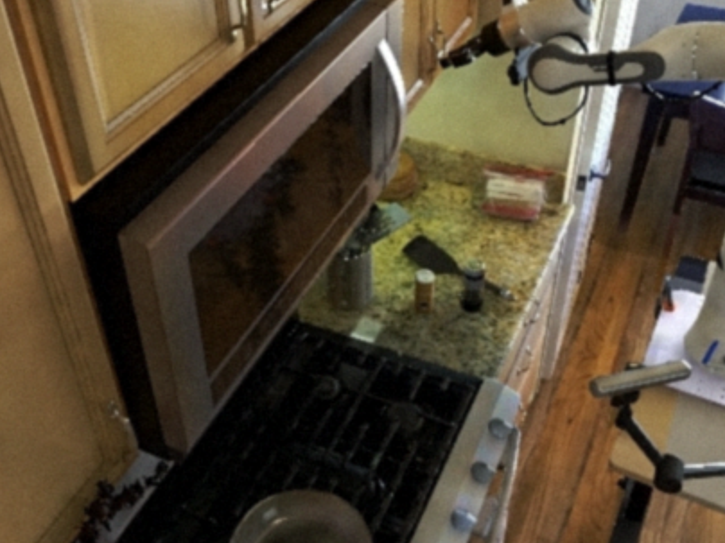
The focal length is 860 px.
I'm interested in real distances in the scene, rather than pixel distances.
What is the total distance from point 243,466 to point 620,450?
799mm

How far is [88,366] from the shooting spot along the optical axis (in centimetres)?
105.8

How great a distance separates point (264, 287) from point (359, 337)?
0.860 meters

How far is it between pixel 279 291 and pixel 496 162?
52.69 inches

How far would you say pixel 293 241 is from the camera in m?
1.336

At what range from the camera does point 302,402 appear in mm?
2001

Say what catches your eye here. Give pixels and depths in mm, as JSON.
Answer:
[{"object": "utensil holder", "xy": [345, 301], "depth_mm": 2168}, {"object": "stove grate", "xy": [241, 477], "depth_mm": 1802}, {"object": "microwave door", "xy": [232, 296], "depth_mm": 1195}]

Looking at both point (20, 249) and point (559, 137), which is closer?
point (20, 249)

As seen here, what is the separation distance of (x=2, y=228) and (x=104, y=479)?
0.444 m

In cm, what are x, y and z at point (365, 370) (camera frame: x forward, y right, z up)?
(207.5, 0.6, -23.6)

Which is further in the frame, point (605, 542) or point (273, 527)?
point (605, 542)

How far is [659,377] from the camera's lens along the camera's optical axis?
1369 millimetres

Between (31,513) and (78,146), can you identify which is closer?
(78,146)

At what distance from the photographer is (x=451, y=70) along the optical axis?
2.422 meters

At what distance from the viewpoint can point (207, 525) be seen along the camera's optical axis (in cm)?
175.7

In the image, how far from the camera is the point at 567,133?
2.388m

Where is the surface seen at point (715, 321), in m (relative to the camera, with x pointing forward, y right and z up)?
(1.917, 0.773, -0.109)

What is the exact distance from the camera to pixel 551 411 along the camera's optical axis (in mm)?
3113
